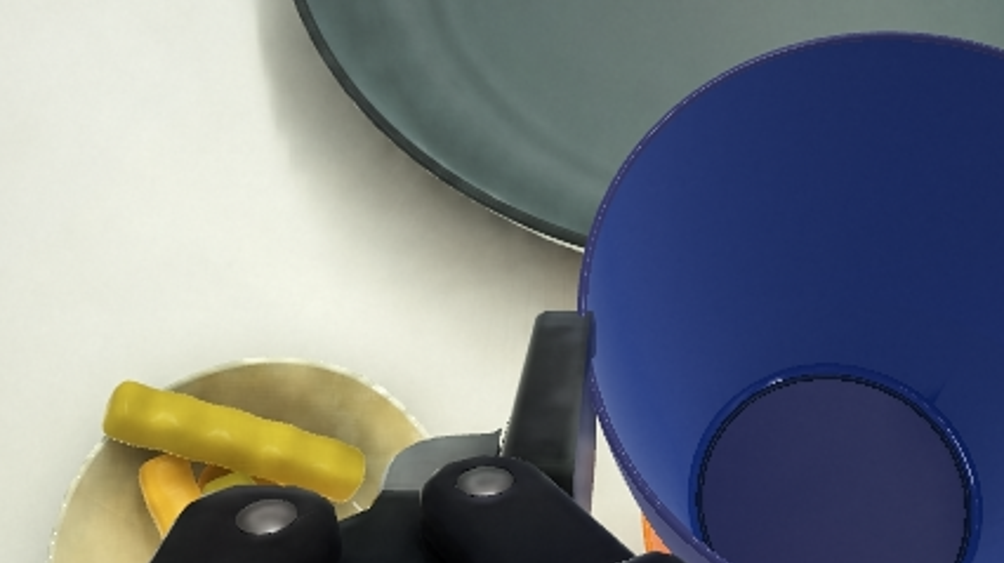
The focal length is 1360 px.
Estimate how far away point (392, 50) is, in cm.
36.0
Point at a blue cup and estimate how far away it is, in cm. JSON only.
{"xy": [859, 392], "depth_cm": 23.7}
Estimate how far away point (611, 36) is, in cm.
36.5
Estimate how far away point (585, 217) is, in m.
0.337
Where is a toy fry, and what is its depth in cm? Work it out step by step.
Pixel: (319, 467)
Edges: (106, 405), (362, 475)
Size in pixels = √((362 − 106)² + (475 − 405)²) = 265 px
Physical size ≈ 5.5 cm
Depth = focal length × physical size / size in pixels = 1360 × 5.5 / 265 = 28.2 cm
